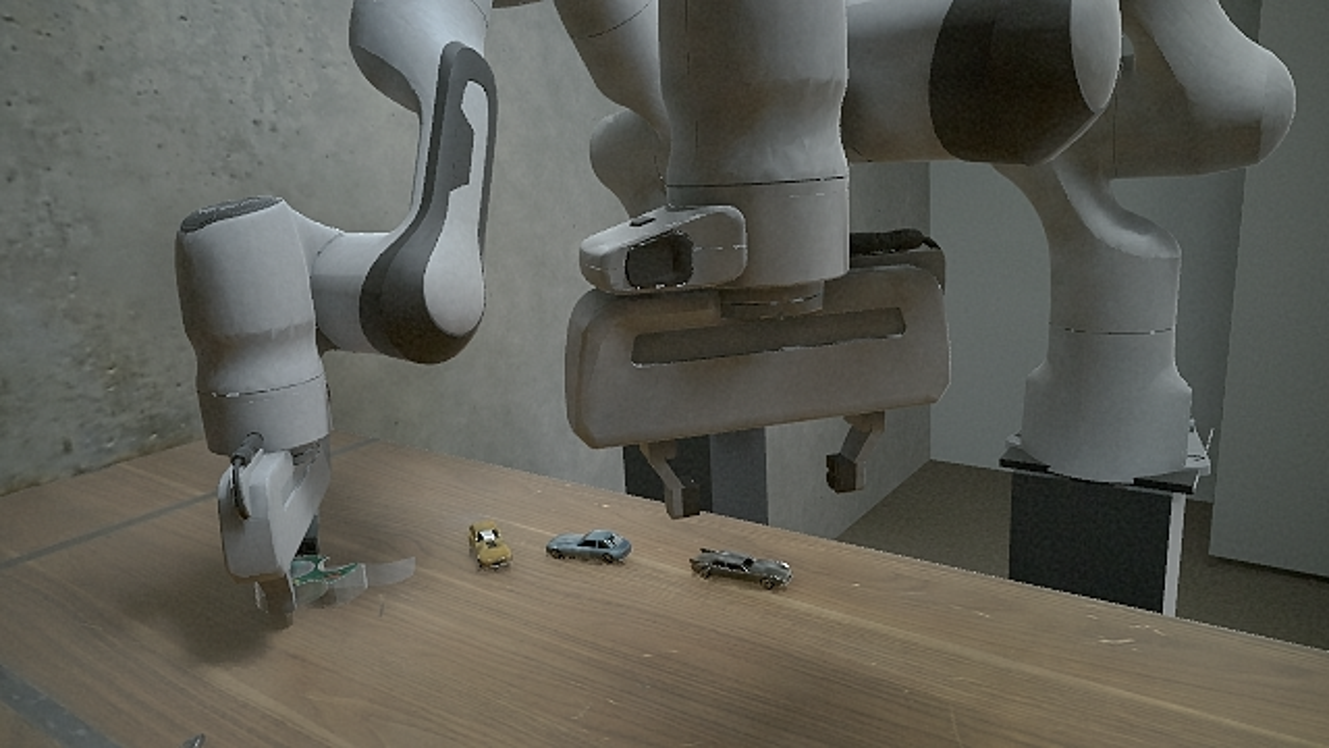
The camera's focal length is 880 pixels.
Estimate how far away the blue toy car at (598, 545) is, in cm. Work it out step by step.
Actual size ≈ 7.2 cm
Endpoints: (550, 540), (633, 550)
Size in pixels = √((633 − 550)² + (550 − 540)²) = 84 px
Distance = focal length × actual size / size in pixels = 880 × 7.2 / 84 = 75.4 cm
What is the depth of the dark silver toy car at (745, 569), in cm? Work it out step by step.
Actual size ≈ 8.0 cm
Endpoints: (689, 560), (790, 577)
Size in pixels = √((790 − 689)² + (577 − 560)²) = 102 px
Distance = focal length × actual size / size in pixels = 880 × 8.0 / 102 = 69.0 cm
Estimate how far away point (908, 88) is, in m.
0.406
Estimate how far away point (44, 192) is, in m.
0.989
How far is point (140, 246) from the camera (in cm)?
107.3
